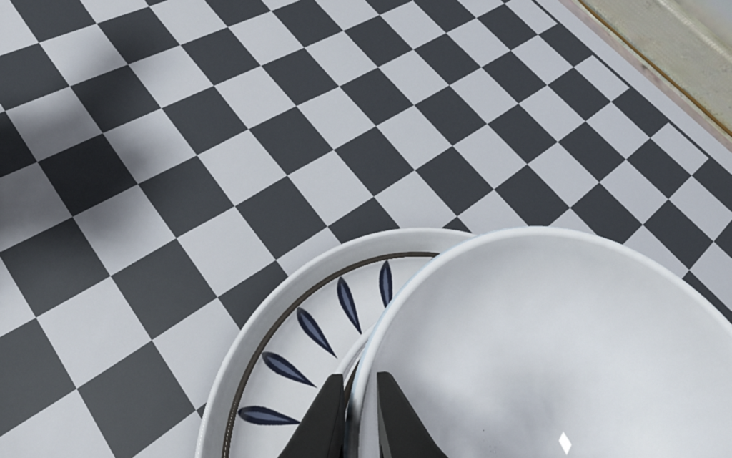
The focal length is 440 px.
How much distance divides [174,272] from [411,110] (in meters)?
0.20

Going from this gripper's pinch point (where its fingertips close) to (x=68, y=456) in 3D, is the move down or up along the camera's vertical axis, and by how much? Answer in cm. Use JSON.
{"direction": "down", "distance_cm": 6.8}

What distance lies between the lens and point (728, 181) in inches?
14.33

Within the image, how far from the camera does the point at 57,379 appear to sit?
0.22 m

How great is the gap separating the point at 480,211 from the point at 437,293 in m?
0.19

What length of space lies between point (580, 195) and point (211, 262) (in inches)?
10.52

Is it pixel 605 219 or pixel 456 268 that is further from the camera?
pixel 605 219

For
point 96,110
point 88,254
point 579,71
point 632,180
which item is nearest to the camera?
point 88,254

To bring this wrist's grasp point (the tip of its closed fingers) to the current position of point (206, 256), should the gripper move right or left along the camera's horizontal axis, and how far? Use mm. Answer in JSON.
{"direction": "left", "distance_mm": 93}

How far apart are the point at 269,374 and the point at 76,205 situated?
162 mm

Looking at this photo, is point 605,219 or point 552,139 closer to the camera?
point 605,219

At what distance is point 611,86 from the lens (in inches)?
15.25

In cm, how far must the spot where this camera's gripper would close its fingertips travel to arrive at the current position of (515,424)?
8.0

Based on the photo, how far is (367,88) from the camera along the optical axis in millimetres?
336

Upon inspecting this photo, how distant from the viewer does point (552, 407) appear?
0.512 ft

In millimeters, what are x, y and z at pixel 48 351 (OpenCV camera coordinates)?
(-162, 62, 223)

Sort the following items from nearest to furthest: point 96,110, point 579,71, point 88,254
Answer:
point 88,254 → point 96,110 → point 579,71

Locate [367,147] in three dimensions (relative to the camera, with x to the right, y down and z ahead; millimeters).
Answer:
(1, -59, 313)

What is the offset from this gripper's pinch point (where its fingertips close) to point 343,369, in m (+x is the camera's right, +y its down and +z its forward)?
(-0.007, 0.009, 0.047)

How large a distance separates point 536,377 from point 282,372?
0.11m

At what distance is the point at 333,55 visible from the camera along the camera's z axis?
34.4 cm

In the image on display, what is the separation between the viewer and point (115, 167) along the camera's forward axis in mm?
272

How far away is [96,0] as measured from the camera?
1.053 feet

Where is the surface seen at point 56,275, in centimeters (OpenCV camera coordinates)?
(-16.9, 2.5, 23.9)

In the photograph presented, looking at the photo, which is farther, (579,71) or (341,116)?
(579,71)

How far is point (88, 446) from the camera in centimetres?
20.9

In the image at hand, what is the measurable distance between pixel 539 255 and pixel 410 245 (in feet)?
0.35
